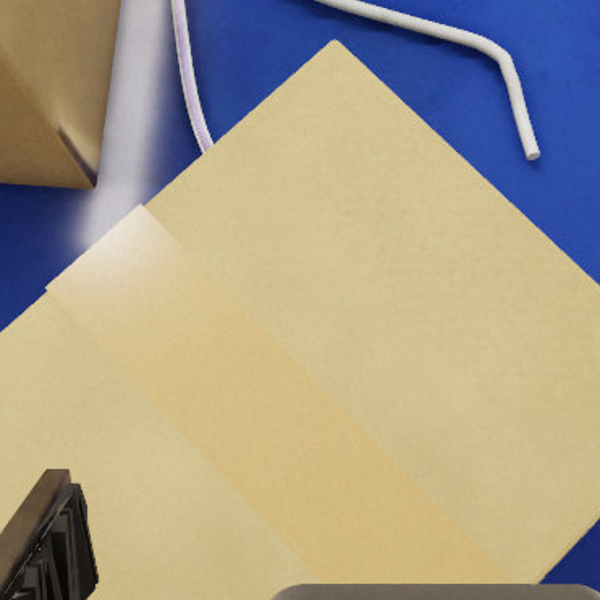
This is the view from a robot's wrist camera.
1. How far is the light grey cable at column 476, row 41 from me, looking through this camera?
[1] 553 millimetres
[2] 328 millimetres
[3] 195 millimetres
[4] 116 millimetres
[1] 553 millimetres
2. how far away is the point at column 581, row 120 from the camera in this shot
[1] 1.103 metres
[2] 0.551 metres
[2] 0.551 metres
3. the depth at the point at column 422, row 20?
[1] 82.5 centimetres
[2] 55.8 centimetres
[2] 55.8 centimetres
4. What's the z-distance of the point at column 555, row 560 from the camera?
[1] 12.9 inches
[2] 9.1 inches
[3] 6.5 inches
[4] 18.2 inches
[1] 12.9 inches
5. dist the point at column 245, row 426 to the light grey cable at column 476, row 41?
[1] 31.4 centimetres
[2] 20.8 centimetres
[1] 31.4 centimetres
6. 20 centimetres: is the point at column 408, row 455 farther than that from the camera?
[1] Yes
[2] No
[1] Yes
